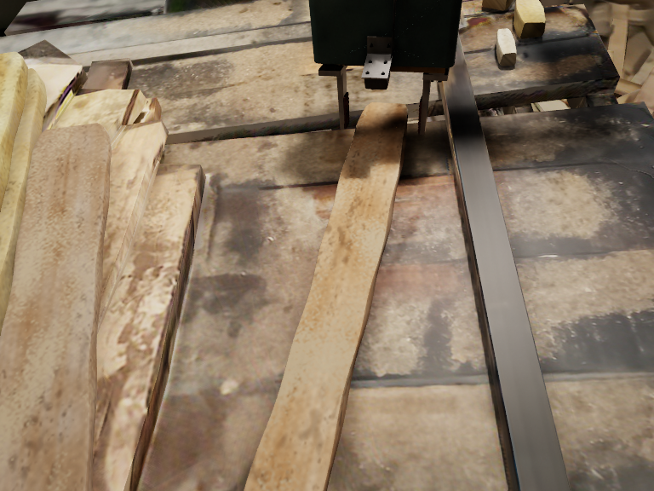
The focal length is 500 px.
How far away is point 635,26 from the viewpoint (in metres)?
1.990

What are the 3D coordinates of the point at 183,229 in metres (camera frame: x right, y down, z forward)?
(-0.158, -0.017, 0.554)

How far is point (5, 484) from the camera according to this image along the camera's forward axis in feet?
1.249

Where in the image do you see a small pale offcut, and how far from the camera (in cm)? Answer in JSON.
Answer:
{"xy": [504, 43], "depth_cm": 68.4}

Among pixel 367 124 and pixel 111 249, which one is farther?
pixel 367 124

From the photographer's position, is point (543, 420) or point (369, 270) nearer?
point (543, 420)

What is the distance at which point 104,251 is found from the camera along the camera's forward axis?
0.525 meters

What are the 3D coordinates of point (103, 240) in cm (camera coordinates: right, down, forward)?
(-23.2, -0.5, 52.1)

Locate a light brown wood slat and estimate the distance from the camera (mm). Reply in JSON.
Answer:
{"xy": [295, 438], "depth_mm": 403}

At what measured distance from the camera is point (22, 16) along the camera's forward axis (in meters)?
0.958

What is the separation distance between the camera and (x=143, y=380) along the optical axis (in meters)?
0.450

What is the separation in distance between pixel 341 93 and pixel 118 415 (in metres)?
0.405

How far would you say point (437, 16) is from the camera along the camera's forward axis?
1.614 feet

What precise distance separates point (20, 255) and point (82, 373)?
0.498 ft

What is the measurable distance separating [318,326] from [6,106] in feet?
1.452

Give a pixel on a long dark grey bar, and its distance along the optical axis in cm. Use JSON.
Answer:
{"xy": [488, 238], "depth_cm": 49.8}

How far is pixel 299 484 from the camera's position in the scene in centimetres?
38.2

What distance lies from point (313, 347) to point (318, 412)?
5.9 cm

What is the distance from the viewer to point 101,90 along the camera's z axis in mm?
681

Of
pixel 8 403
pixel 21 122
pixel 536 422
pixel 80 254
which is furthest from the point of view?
pixel 21 122
